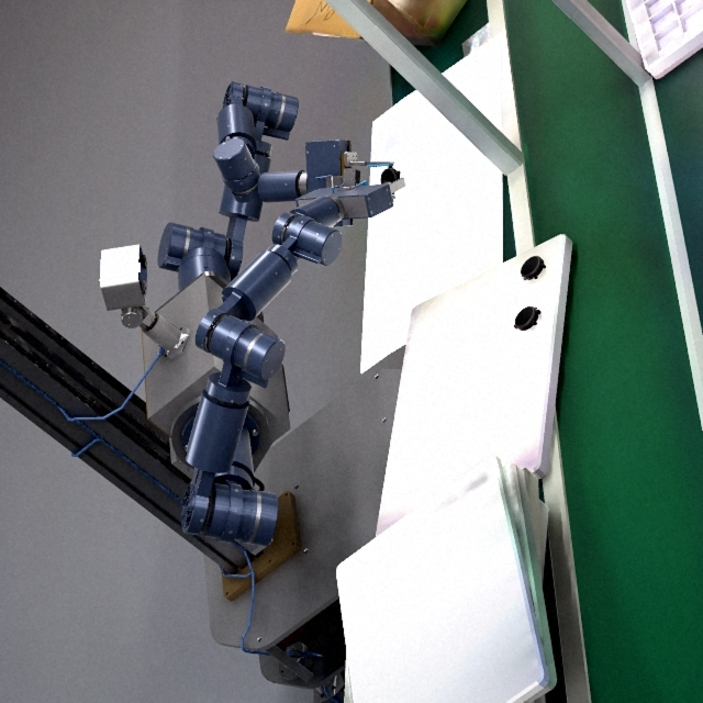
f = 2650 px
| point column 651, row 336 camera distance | 4.25 m |
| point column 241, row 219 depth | 5.20 m |
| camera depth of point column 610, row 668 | 3.85 m |
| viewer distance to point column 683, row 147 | 4.50 m |
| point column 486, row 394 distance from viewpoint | 4.42 m |
